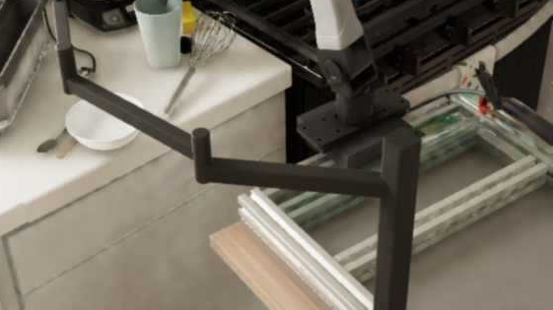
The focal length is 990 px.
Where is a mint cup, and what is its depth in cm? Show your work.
Pixel: (162, 31)
Edges: (140, 30), (181, 30)
Size in the image = 181 - 140 = 41 px
Actual size ≈ 7.4 cm
Distance from the camera = focal length * actual size / size in the image = 990 * 7.4 / 41 = 178.7 cm
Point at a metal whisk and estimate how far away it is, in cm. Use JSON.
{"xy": [174, 100], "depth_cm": 173.2}
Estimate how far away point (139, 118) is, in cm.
120.1
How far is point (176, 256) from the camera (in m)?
1.877
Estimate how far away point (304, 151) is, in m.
1.965
